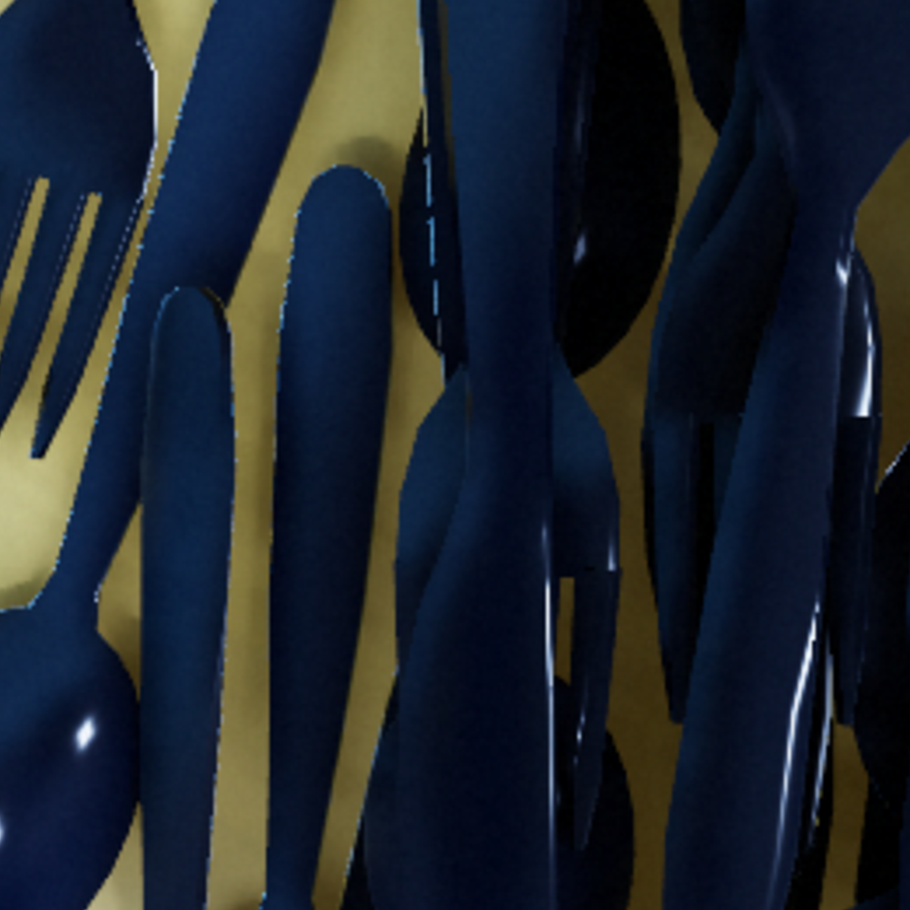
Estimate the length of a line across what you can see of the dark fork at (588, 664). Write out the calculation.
Real size ≈ 4.6 cm
Edges: (588, 406), (588, 826)
Size in the image = 826 − 406 = 420 px
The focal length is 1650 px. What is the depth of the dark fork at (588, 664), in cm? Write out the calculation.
Depth = focal length × real size ÷ size in the image = 1650 × 4.6 ÷ 420 = 18.1 cm
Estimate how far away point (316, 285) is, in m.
0.19
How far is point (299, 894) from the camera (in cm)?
19.9
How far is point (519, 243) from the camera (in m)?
0.17
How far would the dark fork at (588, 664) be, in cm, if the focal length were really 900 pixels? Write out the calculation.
Depth = focal length × real size ÷ size in the image = 900 × 4.6 ÷ 420 = 9.9 cm
